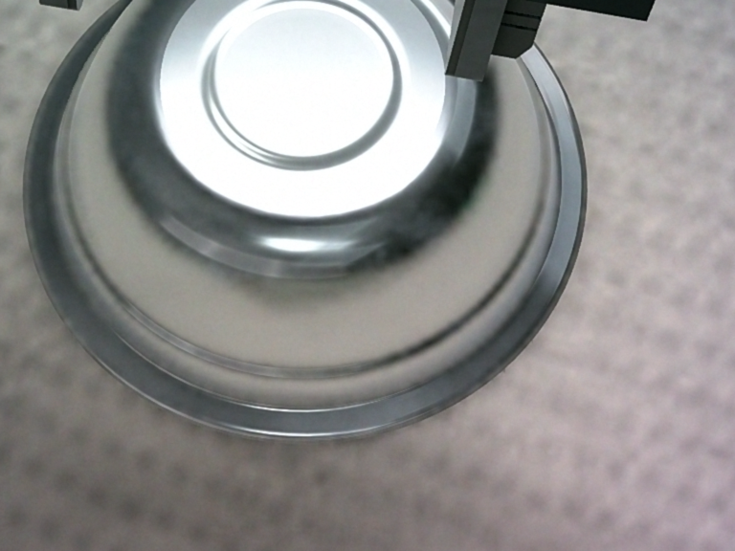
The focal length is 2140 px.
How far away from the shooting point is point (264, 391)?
463 mm

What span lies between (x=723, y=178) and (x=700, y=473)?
0.07 metres

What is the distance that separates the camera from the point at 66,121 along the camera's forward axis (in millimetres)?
482

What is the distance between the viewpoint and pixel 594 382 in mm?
474

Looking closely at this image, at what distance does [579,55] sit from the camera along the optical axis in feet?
1.67

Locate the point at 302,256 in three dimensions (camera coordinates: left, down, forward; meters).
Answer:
(0.013, -0.004, 0.438)

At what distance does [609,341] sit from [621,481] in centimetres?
3.3

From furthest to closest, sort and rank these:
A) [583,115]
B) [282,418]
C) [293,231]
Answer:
[583,115] → [282,418] → [293,231]

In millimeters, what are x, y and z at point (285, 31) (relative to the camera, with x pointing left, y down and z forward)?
(17, -52, 456)

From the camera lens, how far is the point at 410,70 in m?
0.45

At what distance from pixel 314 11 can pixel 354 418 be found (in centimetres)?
8.9

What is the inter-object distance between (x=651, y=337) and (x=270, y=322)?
8.9 centimetres

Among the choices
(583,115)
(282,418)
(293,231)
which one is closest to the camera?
(293,231)

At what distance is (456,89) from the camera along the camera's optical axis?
1.478 ft

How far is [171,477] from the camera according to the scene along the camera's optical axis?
0.46 m

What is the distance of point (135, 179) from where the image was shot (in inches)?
17.55

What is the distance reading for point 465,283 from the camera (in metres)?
0.46

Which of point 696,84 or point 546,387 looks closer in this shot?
point 546,387

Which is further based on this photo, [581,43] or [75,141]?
[581,43]

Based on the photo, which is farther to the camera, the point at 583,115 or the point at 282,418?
the point at 583,115

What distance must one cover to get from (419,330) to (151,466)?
0.07 metres

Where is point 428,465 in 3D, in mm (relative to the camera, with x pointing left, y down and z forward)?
(-13, 41, 465)

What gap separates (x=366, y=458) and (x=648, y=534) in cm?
6.3
